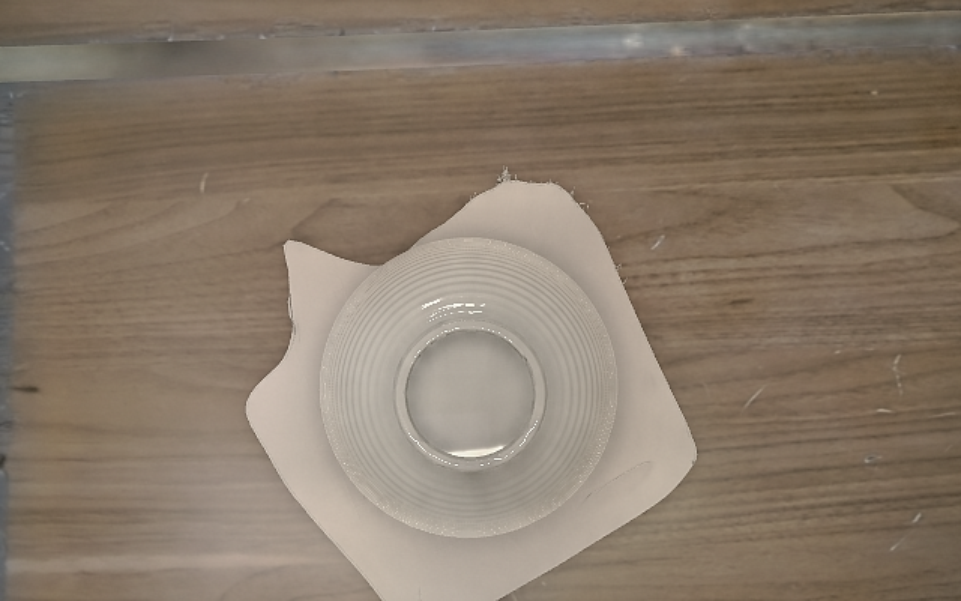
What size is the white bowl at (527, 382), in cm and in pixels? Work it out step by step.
Physical size ≈ 12.9 cm
Edges: (468, 237), (468, 537)
Size in pixels = 537 - 237 = 300 px
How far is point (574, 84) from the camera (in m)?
0.328
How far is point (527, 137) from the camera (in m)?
0.325
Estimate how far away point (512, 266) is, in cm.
27.6
